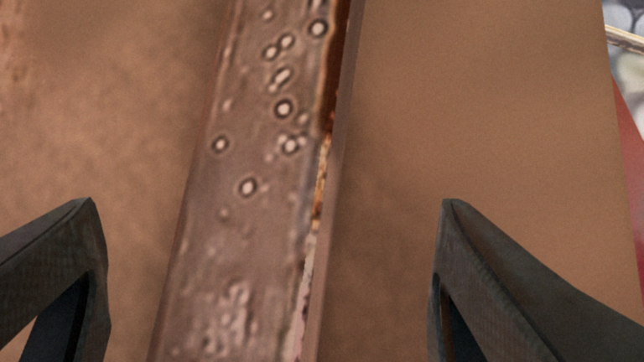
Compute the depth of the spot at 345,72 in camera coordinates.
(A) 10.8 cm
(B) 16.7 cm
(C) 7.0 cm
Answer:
B
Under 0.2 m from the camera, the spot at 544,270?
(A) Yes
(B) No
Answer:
A
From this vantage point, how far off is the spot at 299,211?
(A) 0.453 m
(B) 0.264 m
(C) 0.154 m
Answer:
C
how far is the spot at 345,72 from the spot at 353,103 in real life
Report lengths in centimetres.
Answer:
1.8 cm
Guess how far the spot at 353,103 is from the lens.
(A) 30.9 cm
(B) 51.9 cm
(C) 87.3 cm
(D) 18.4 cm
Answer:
D
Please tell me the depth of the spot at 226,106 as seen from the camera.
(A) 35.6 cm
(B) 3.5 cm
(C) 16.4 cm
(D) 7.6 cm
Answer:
C
